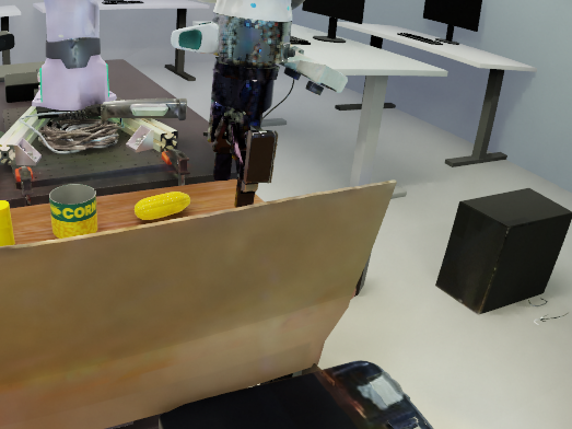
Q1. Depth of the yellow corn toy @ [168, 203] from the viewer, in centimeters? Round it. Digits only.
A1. 74

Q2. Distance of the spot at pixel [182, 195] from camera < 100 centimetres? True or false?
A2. true

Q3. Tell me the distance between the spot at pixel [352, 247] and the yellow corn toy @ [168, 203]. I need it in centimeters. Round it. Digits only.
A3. 30

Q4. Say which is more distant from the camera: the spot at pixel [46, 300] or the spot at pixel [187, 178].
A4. spot at pixel [187, 178]

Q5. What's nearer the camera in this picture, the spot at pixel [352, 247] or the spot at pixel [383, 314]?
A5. spot at pixel [352, 247]

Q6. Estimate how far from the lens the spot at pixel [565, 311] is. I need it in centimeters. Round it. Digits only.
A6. 202

